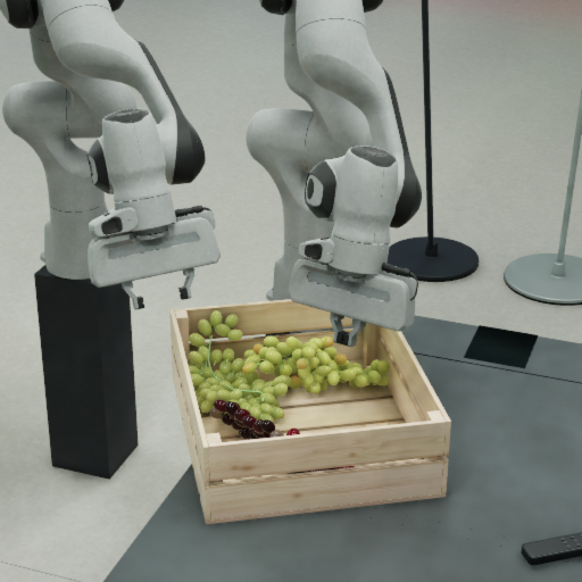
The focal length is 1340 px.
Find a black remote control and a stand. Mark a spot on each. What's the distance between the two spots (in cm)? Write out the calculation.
Black remote control: at (556, 550), depth ≈ 189.3 cm
Stand: at (557, 269), depth ≈ 369.9 cm
Gap in the image plane ≈ 55.8 cm
Depth gap = 369.9 - 189.3 = 180.6 cm
Distance = √(gap in the image plane² + depth gap²) = √(55.8² + 180.6²) = 189.0 cm
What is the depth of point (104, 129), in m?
2.004
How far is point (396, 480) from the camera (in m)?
1.997
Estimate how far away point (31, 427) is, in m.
3.057
